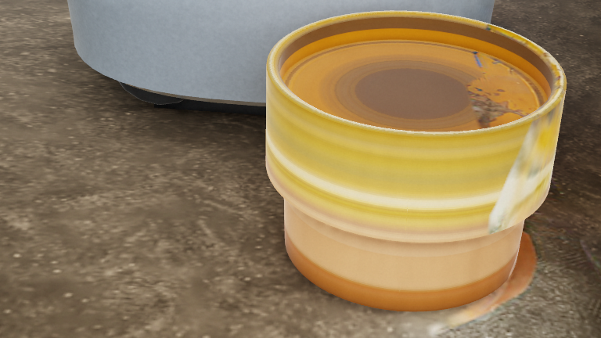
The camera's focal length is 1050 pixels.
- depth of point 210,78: 123 cm
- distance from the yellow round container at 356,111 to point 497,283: 23 cm
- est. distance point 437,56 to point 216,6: 26 cm
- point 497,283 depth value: 104 cm
